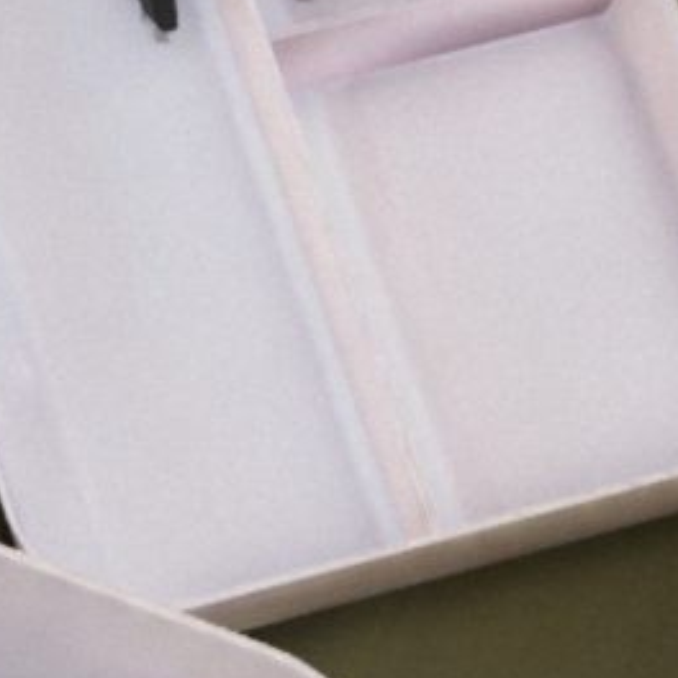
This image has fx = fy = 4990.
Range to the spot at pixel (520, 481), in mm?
Approx. 964 mm

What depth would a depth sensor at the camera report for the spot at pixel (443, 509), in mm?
Approx. 960 mm

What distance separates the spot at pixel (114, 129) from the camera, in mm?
Approx. 986 mm

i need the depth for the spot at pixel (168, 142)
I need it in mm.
Approx. 986 mm

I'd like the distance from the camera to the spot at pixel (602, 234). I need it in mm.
Approx. 986 mm

